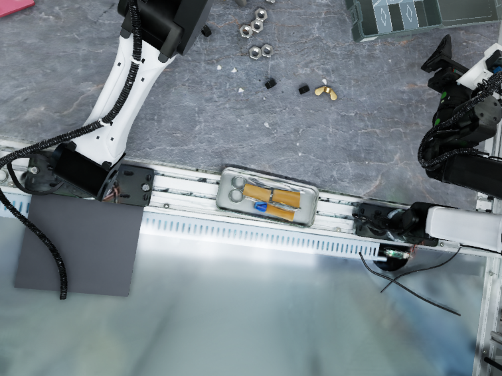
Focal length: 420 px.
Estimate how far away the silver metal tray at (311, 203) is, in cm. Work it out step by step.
Physical span ≈ 20.2 cm
Opposite edges: (218, 187), (316, 206)
Span in the image = √((316 − 218)² + (206 − 187)²) = 100 px
Depth = focal length × physical span / span in the image = 420 × 20.2 / 100 = 84.8 cm
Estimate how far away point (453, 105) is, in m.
0.776
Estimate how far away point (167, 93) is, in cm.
80.1
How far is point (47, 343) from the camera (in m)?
0.734
